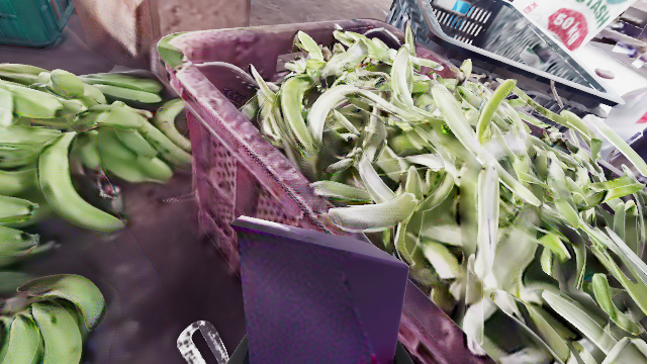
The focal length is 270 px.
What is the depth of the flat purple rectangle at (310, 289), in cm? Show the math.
Actual size ≈ 4.7 cm
Endpoints: (242, 289), (406, 289)
Size in pixels = 406 - 242 = 164 px
Depth = focal length · actual size / size in pixels = 270 · 4.7 / 164 = 7.7 cm
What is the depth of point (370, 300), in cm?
8.0
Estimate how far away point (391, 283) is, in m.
0.078
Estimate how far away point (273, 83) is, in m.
0.338
